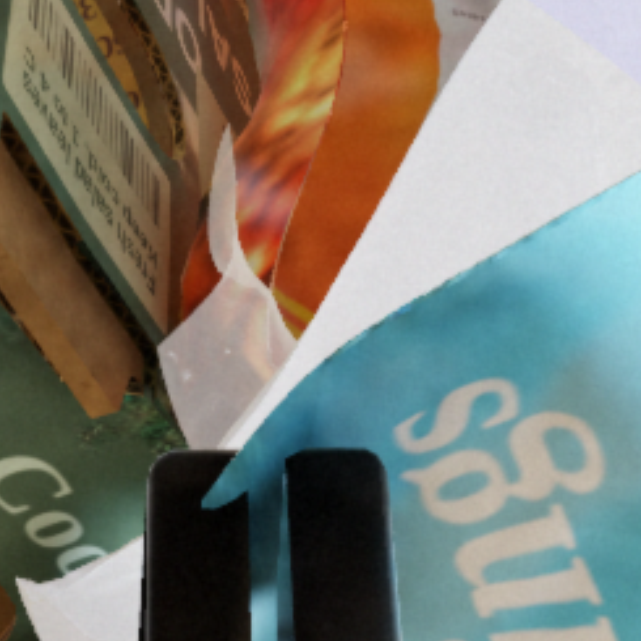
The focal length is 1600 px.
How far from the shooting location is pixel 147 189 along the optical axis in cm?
36.1

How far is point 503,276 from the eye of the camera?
0.113 meters

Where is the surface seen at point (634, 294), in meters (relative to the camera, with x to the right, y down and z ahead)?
(0.024, -0.002, 0.122)

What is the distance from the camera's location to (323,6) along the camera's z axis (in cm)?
39.6

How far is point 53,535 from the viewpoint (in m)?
0.351

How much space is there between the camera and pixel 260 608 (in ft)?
0.425

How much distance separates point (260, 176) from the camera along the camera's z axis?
0.350 metres

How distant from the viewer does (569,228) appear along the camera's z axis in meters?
0.112

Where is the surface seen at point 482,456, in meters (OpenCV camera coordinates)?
(0.013, 0.011, 0.132)

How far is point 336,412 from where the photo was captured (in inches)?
4.56

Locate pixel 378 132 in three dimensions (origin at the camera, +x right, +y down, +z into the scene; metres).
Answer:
(0.013, -0.042, 0.356)

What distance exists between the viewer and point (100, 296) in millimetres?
324

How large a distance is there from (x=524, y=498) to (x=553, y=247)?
3.1cm
